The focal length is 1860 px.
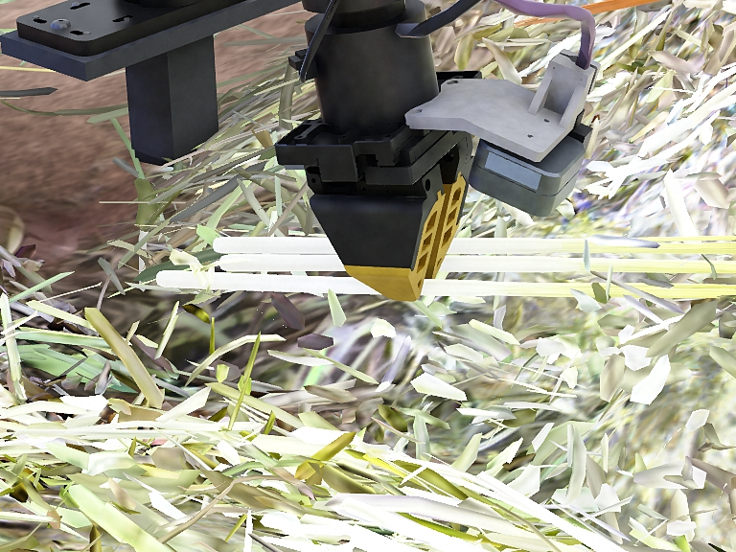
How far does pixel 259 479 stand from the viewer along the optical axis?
2.190 ft

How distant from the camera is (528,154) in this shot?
32.36 inches

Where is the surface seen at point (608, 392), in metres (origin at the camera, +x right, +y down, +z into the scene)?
(0.108, 0.053, 0.839)

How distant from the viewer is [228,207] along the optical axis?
1138 millimetres

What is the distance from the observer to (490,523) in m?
0.633

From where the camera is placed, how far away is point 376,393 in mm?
975

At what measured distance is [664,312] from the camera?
907 millimetres

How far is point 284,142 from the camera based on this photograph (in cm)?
86.3

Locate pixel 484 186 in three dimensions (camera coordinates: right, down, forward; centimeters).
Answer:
(5.3, -4.0, 83.9)

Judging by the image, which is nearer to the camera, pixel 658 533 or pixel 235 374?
pixel 658 533

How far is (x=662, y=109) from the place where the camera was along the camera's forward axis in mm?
1029

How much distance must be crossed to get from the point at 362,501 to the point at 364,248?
25.1 cm

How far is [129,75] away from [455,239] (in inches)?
14.06

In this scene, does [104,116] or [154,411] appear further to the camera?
[104,116]

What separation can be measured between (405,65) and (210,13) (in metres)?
0.370

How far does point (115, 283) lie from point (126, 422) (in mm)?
421

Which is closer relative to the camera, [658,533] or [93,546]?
[93,546]
